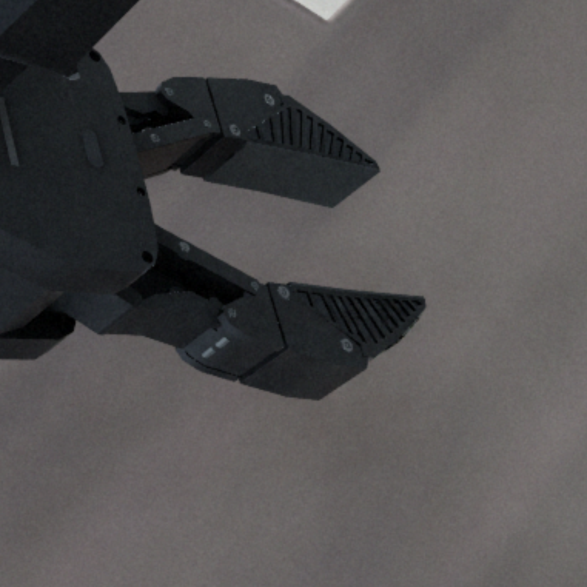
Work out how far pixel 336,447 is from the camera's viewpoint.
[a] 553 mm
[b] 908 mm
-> [a] 553 mm
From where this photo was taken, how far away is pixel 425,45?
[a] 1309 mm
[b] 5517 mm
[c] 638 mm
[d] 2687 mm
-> [c] 638 mm
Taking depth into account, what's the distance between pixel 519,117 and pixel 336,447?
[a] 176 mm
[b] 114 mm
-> [a] 176 mm
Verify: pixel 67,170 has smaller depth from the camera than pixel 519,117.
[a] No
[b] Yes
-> [b] Yes
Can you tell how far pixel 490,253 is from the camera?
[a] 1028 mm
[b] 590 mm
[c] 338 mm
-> [b] 590 mm
